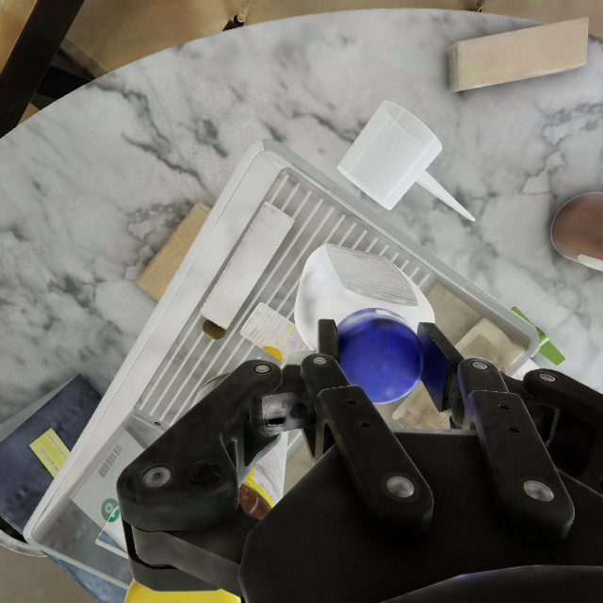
Relative to the camera, the wooden block @ (495, 63) sits at a depth of 23.0 cm.
In terms of distance to the camera, between pixel (73, 26) and the small translucent container @ (397, 154) the larger belongs to pixel (73, 26).
The z-distance from the camera to the white rectangular block @ (221, 303) is 27.7 cm.
Given pixel (225, 461) and pixel (123, 269), the farther one from the lens is pixel (123, 269).
Depth-wise, of pixel (283, 505) and pixel (126, 43), the nearer is pixel (283, 505).
In camera coordinates, pixel (322, 405) has a depth of 9.9 cm.
